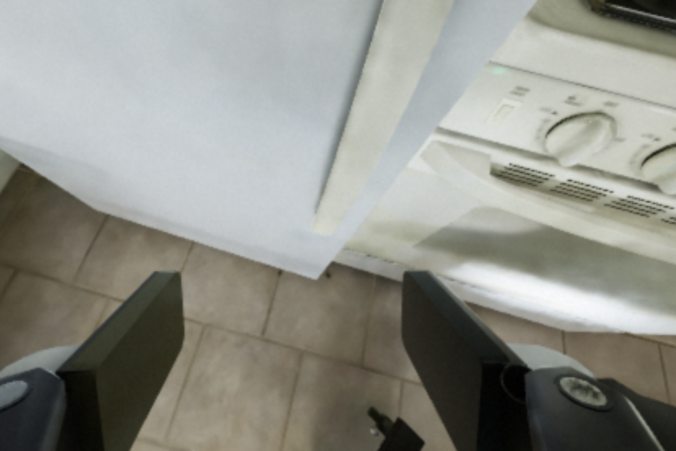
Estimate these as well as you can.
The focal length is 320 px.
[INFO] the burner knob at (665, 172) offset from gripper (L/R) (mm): right by 337
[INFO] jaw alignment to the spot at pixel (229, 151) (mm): left by 76; up by 22
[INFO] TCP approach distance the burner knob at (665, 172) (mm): 207
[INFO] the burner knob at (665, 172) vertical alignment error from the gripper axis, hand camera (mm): up by 7
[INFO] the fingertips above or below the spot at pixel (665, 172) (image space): below
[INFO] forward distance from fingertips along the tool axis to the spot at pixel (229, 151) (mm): 280
